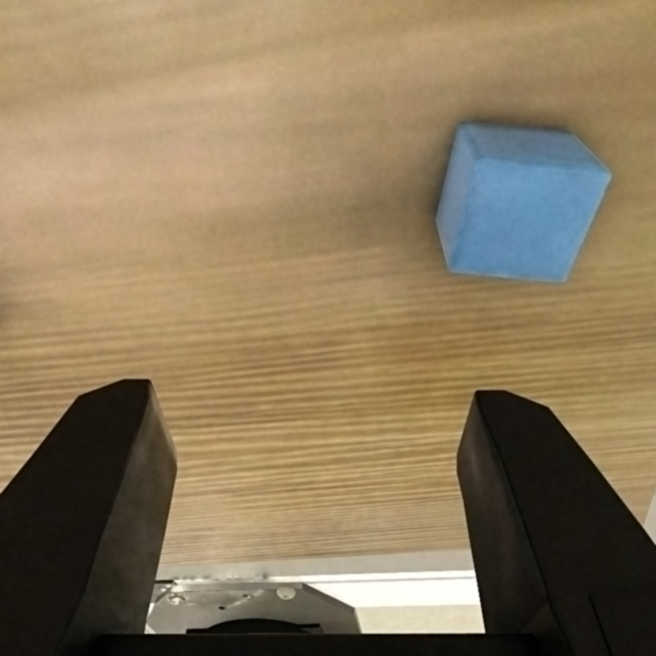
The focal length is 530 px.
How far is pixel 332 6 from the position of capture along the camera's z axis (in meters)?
0.118

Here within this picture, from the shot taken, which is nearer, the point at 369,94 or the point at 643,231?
the point at 369,94

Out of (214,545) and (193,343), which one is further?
(214,545)

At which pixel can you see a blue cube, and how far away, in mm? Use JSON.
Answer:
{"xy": [502, 171], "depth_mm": 112}

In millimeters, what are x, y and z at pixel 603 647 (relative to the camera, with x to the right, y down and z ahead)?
(29, 34, 55)

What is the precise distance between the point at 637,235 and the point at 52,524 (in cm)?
15.8

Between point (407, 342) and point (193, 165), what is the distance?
0.287 feet

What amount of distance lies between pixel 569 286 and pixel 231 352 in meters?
0.112

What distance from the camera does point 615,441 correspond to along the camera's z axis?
20.6cm

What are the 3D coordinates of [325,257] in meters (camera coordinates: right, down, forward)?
(-0.001, -0.021, 0.158)

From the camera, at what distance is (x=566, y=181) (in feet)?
0.371

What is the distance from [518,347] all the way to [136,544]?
5.48 inches

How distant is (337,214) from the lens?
5.89 inches

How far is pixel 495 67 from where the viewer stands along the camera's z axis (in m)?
0.125

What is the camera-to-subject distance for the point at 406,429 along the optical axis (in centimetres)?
20.5

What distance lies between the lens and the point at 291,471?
0.224m

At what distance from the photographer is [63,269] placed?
16.4cm

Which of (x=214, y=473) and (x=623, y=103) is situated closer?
(x=623, y=103)
